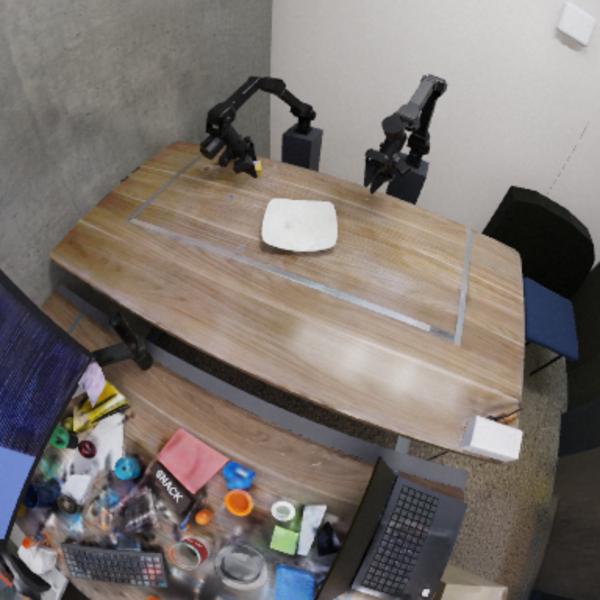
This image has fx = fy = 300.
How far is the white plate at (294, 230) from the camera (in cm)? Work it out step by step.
Physical size ≈ 21.2 cm
Edge pixels: (262, 225), (337, 225)
Size in the image = 337 - 262 = 75 px
Distance = focal length · physical size / size in the image = 300 · 21.2 / 75 = 84.8 cm
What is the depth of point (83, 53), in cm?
50.1
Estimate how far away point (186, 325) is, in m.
0.654
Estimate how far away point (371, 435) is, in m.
1.363
